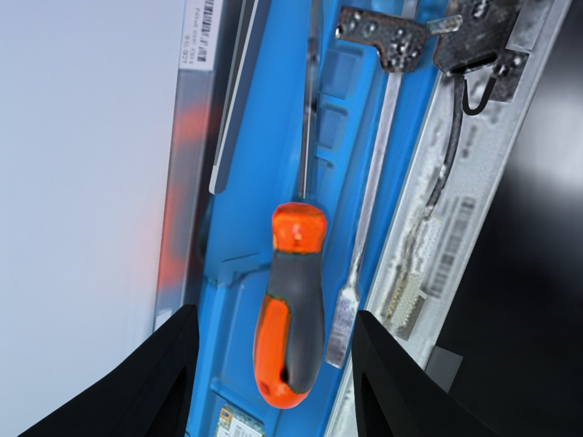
Euclidean distance to the long thin strip at 246,58 from fingertips	9.3 cm.
the orange screwdriver at 282,339 forward separation from the jaw tips along the tool axis	2.6 cm.
the orange screwdriver at 282,339 alignment move from the gripper axis	0.1 cm right, 3.3 cm down.
